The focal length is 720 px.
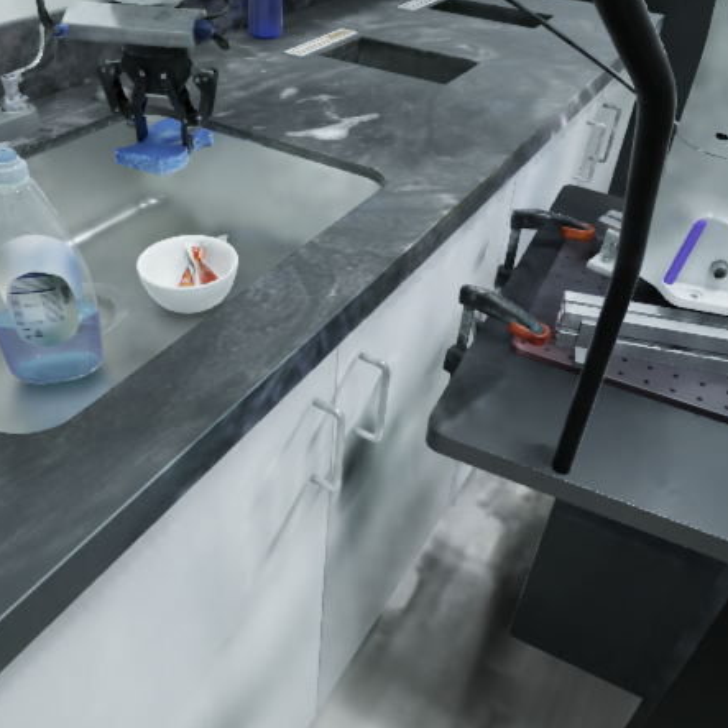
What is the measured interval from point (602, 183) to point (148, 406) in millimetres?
1403

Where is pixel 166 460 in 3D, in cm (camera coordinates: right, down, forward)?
(-13.1, 6.4, 47.9)

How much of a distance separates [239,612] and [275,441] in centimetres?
19.0

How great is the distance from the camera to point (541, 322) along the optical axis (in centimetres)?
81.3

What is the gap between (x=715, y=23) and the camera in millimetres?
668

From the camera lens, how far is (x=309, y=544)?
803 millimetres

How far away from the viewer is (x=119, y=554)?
462 mm

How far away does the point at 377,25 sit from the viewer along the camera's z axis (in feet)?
4.403

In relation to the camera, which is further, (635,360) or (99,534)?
(635,360)

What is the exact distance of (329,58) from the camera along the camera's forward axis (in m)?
1.170

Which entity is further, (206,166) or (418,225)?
(206,166)

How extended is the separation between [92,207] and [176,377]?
52.7 centimetres

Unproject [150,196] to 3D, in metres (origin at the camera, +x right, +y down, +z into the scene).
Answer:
(-0.313, -0.246, 1.038)

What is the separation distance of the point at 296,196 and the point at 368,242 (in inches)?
9.91

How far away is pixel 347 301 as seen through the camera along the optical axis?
0.635 m

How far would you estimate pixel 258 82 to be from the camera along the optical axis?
1.059m

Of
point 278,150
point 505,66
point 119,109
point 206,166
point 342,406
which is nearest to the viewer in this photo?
point 342,406
